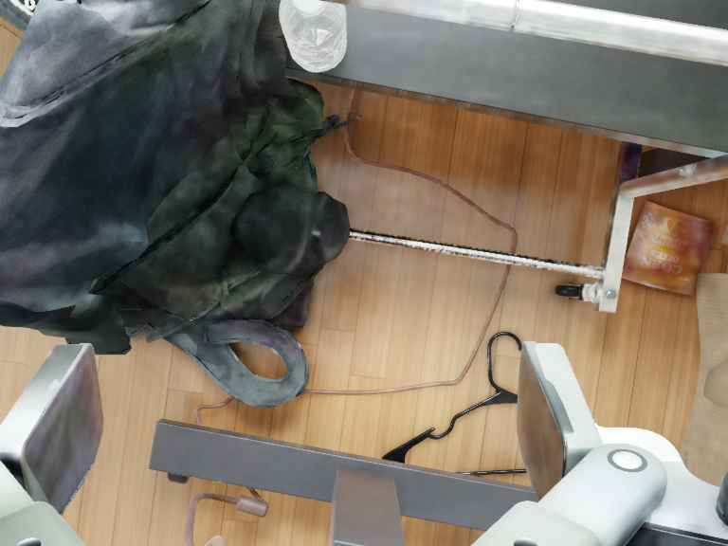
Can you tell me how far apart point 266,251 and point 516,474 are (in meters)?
0.546

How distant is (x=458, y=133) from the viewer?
136.6 cm

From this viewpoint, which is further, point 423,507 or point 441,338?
point 441,338

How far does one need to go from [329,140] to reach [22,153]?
77.2cm

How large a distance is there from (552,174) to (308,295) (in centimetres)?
43.4

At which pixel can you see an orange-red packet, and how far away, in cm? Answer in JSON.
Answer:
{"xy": [651, 253], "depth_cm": 134.9}

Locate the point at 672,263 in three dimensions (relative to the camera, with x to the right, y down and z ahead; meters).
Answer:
(0.486, -0.016, 1.349)

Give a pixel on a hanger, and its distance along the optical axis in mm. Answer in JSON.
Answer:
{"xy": [500, 396], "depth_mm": 1374}

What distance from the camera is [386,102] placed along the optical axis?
1363 mm

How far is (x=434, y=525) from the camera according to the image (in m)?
1.382

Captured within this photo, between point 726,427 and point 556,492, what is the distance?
1.235 m

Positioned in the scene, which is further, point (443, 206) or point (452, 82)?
point (443, 206)

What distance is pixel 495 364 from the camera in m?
1.377

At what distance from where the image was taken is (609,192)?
4.501 feet

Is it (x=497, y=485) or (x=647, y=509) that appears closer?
(x=647, y=509)

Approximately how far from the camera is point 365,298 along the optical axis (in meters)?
1.371

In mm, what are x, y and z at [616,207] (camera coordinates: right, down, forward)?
(368, -96, 1246)

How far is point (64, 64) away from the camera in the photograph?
0.594 meters

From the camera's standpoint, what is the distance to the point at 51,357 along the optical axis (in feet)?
0.527
